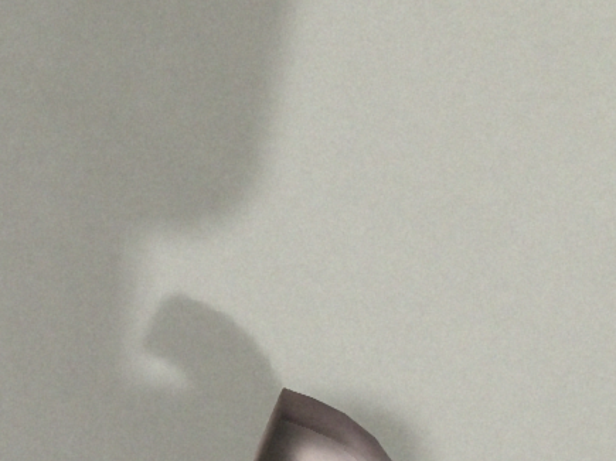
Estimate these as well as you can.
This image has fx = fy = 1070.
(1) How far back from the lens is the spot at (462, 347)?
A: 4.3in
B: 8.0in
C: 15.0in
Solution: A
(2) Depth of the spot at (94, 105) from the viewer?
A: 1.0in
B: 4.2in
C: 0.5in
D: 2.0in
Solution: B
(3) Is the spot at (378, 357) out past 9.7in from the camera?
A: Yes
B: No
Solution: B
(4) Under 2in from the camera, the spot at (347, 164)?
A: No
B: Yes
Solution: A
